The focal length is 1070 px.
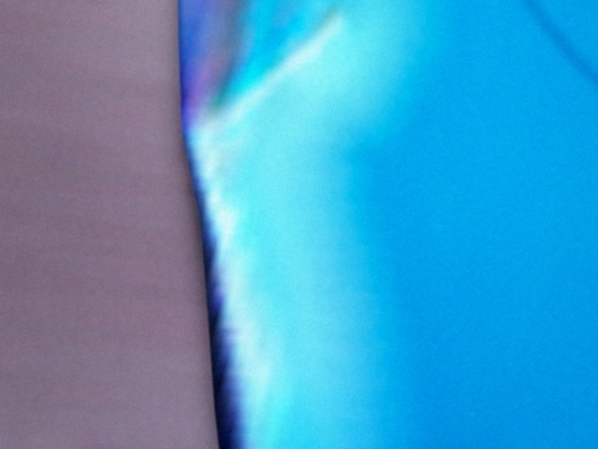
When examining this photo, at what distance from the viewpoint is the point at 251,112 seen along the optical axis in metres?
0.190

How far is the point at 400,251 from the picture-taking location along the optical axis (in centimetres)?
19.2

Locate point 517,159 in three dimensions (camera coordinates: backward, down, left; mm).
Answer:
(-198, -12, -40)

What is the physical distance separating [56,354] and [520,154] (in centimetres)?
9.1

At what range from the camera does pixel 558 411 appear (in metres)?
0.197

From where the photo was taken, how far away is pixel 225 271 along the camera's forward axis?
0.620 ft

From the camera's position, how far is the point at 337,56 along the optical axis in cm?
19.1

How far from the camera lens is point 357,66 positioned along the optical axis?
0.631ft

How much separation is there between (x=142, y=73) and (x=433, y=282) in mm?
64

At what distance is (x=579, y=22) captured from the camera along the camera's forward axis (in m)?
0.203

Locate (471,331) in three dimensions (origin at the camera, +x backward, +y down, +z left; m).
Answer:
(-0.194, 0.019, -0.031)

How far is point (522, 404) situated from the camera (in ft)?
0.641

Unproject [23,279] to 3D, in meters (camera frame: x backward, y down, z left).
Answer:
(-0.186, 0.010, 0.048)

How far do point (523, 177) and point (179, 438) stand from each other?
0.257 ft

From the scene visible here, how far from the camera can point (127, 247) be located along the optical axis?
0.191 m

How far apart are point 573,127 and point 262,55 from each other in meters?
0.060
